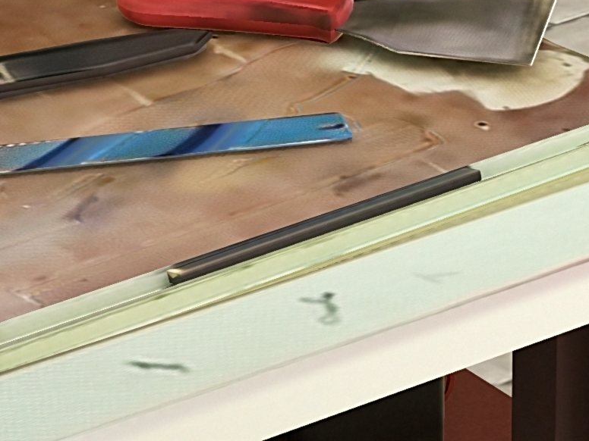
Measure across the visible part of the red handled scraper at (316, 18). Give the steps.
Real span ≈ 20.3 cm
Edges: (119, 9), (544, 30)
Span in pixels = √((544 - 119)² + (30 - 9)²) = 426 px
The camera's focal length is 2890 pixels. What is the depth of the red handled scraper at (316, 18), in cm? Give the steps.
Distance = focal length × real span / span in pixels = 2890 × 20.3 / 426 = 137.7 cm
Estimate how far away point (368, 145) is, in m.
1.266
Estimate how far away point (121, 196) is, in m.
1.221
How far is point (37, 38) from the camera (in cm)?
137.2
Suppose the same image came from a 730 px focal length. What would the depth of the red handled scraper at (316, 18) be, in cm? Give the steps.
Distance = focal length × real span / span in pixels = 730 × 20.3 / 426 = 34.8 cm
